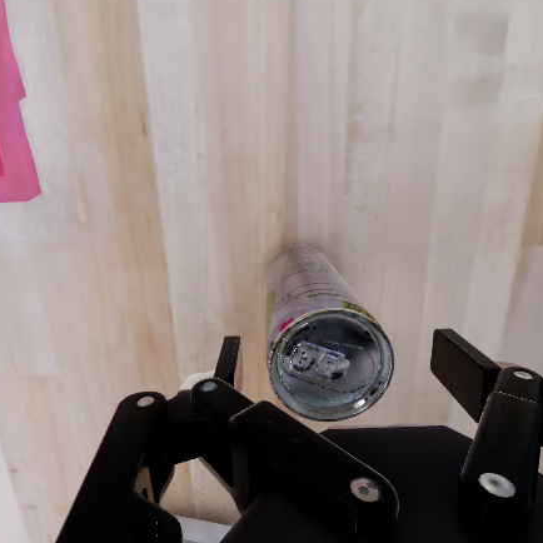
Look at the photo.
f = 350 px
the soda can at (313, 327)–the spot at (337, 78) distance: 18.2 centimeters
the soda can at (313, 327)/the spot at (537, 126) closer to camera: the soda can at (313, 327)
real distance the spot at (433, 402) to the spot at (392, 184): 19.3 centimeters
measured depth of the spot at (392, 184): 25.4 centimeters
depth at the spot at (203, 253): 26.3 centimeters
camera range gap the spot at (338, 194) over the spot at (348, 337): 11.6 centimeters
